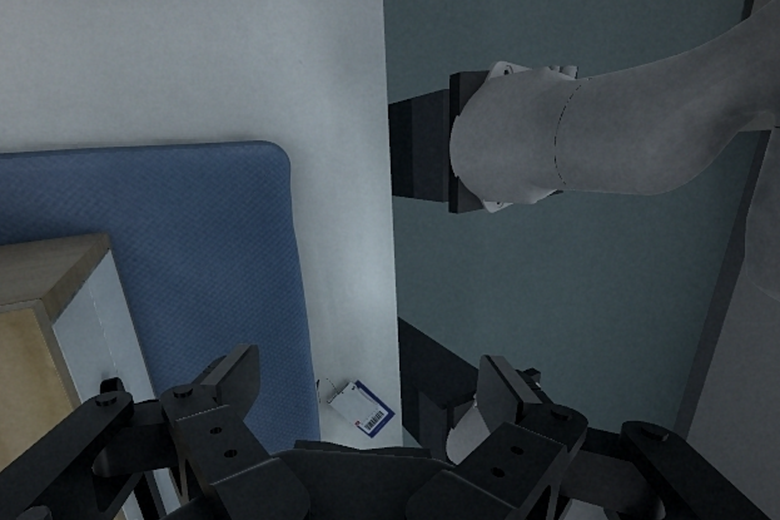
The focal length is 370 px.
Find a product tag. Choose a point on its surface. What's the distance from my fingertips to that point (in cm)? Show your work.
Where the fingertips would meet: at (366, 366), depth ≈ 15.2 cm
Product tag: at (372, 420), depth ≈ 59.6 cm
Forward = object depth - fingertip depth = 59.6 - 15.2 = 44.4 cm
Right of the fingertips ≈ 4.2 cm
Down from the fingertips ≈ 16.4 cm
Total distance = sqrt(forward^2 + right^2 + down^2) = sqrt(44.4^2 + 4.2^2 + 16.4^2) = 47.5 cm
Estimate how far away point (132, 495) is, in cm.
24.1
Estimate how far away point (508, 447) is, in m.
0.075
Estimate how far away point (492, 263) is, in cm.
158.9
